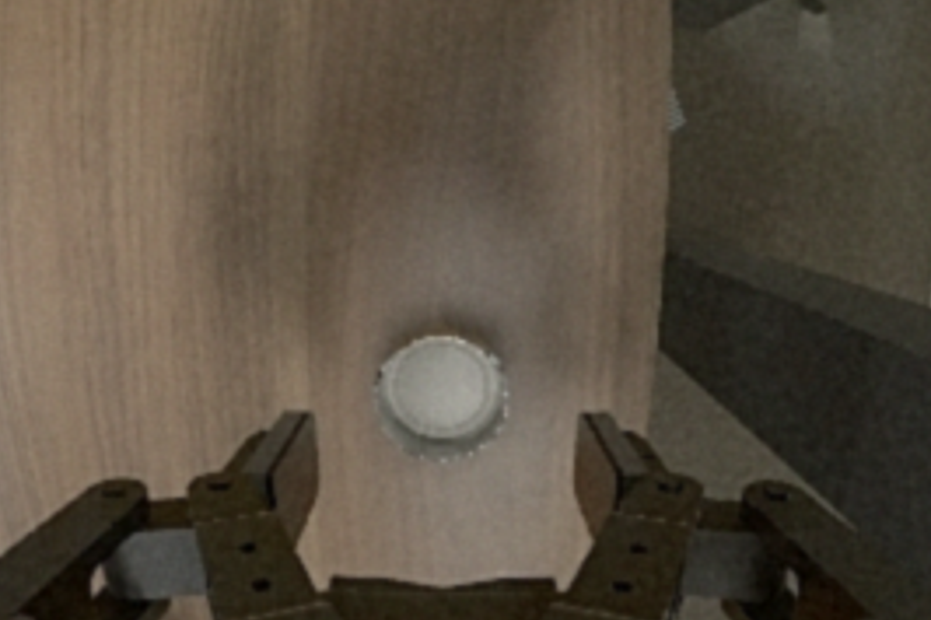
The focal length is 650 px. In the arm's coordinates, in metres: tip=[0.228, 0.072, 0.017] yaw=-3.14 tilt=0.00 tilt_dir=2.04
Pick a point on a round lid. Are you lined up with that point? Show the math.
Round lid: at (446, 394)
Spot straight below the gripper: (447, 387)
Offset right in the picture: about -0.001 m
Offset up in the picture: about -0.003 m
Picture right, in the arm's axes = (cos(yaw), sin(yaw)) = (cos(-3.14), sin(-3.14)) = (-1.000, -0.002)
Picture up, in the arm's axes = (-sin(yaw), cos(yaw)) = (0.002, -1.000)
Move = offset right * picture right + offset up * picture up = -0.001 * (-1.000, -0.002) + (-0.003) * (0.002, -1.000) = (0.001, 0.003) m
Goal = tip + move = (0.228, 0.072) + (0.001, 0.003) = (0.229, 0.075) m
Length of the move = sqrt(0.001^2 + 0.003^2) = 0.003 m
Lined up (within 0.02 m)? 0.003 < 0.02, so yes
